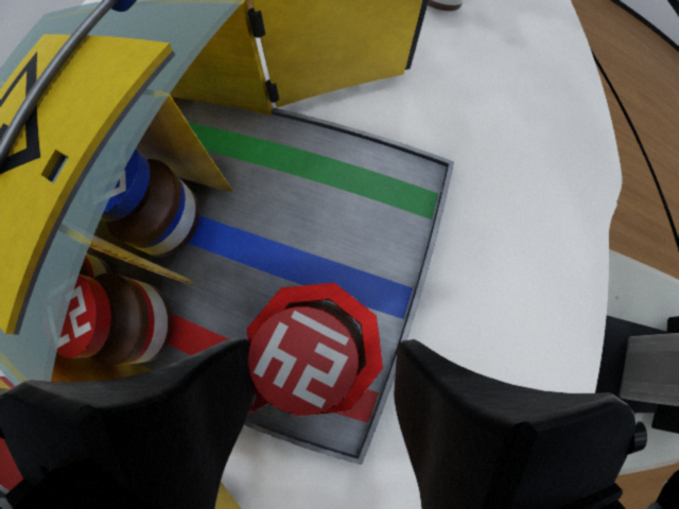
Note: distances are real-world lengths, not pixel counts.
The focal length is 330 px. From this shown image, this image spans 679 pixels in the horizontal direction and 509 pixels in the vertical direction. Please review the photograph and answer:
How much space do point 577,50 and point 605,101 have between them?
65 mm

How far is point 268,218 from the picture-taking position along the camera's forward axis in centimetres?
16.3

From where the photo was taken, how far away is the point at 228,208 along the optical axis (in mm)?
164

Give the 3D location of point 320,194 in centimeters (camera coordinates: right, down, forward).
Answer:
(-1.0, -3.1, 16.6)

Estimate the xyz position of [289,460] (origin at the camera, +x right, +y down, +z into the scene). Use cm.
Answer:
(-2.5, 10.4, 14.1)

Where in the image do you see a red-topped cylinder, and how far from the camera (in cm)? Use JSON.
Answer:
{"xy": [319, 347], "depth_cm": 9.3}

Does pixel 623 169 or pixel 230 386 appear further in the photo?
pixel 623 169

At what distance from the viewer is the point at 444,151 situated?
18.1cm

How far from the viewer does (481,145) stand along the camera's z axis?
18.3cm

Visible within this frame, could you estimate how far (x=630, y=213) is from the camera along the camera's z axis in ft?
3.212

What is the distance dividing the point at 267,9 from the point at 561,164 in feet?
0.658

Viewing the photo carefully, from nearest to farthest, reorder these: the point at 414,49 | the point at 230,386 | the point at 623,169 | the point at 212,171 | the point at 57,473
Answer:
the point at 57,473 < the point at 230,386 < the point at 212,171 < the point at 414,49 < the point at 623,169

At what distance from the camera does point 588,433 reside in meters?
0.028

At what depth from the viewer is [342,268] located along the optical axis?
0.516 ft

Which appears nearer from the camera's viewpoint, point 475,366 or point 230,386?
point 230,386

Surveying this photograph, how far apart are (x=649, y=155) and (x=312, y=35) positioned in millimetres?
1866

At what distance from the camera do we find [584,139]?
189 mm

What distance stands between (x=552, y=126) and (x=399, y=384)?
21.3cm
